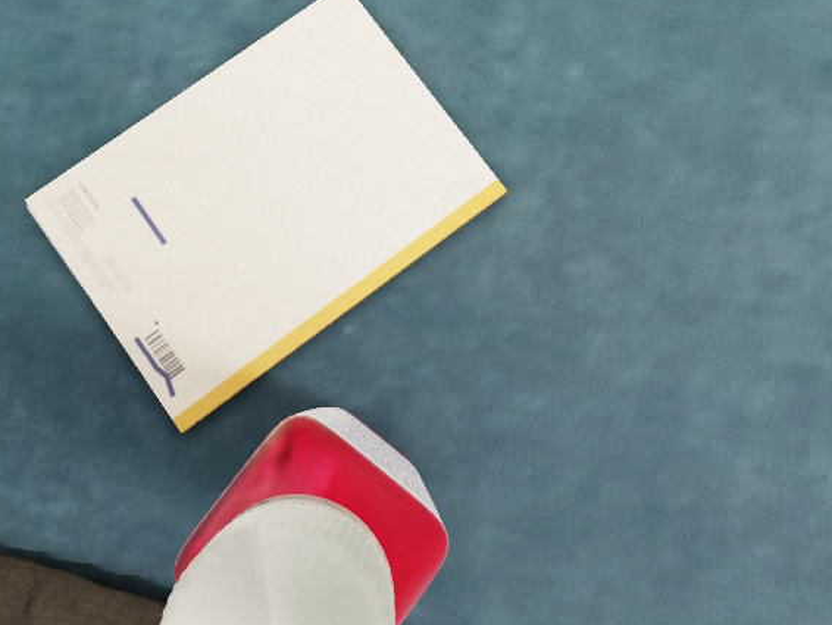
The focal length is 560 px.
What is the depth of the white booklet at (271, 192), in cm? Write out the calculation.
True span ≈ 20.6 cm
Opposite edges: (103, 317), (421, 82)
Span in the image = √((421 - 103)² + (317 - 82)²) = 395 px
Depth = focal length × true span / span in the image = 560 × 20.6 / 395 = 29.2 cm
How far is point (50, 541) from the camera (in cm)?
27.2
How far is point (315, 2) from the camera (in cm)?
30.4
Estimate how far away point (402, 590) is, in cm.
12.2
